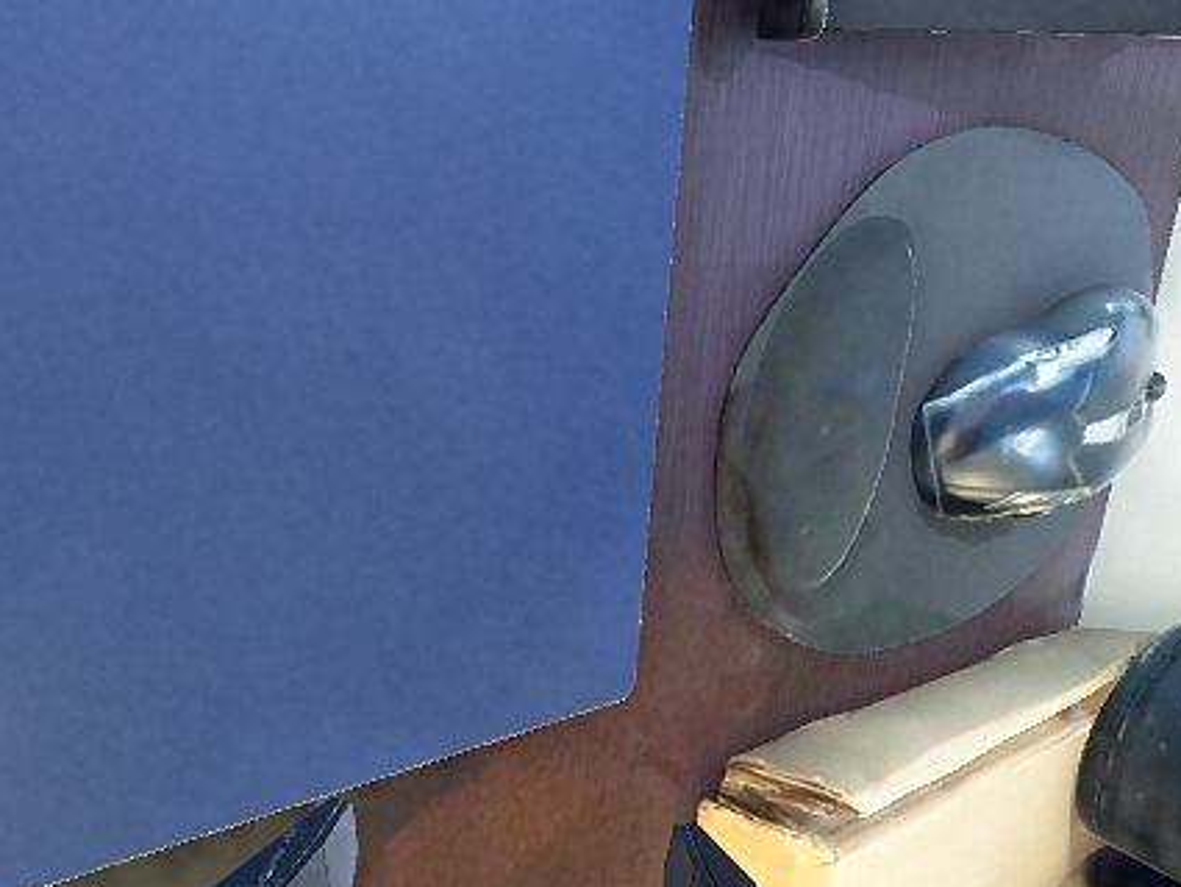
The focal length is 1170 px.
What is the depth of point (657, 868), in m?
0.384
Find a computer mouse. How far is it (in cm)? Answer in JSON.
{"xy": [1087, 387], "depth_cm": 37.9}
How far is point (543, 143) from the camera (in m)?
0.246
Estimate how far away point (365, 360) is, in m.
0.236
